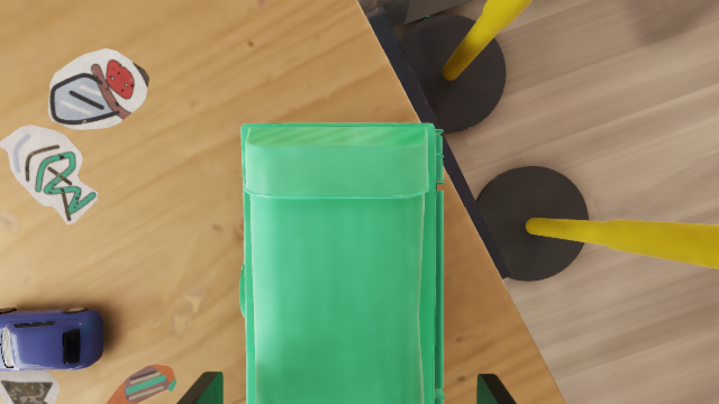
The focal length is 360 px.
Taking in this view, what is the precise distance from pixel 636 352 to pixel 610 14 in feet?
3.479

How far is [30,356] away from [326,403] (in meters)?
0.181

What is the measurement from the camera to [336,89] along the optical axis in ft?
0.677

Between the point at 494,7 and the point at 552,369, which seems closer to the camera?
the point at 494,7

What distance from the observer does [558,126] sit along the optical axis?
1111 mm

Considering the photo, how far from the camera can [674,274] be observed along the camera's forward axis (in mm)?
1140

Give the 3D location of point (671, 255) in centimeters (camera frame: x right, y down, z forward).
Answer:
(48.2, 8.3, 55.9)

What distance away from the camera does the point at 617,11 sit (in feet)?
3.582

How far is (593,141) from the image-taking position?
1114 millimetres

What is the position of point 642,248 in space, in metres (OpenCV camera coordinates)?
(0.481, 0.079, 0.615)

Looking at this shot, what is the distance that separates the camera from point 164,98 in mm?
206

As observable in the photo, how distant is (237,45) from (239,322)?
160 millimetres

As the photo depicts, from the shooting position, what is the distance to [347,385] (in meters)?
0.113

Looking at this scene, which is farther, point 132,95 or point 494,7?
point 494,7

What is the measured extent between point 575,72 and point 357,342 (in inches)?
49.91

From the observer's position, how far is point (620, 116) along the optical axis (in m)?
1.110

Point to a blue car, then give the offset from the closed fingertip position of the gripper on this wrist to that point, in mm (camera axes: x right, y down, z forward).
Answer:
(75, 350), offset (-149, 12, 60)
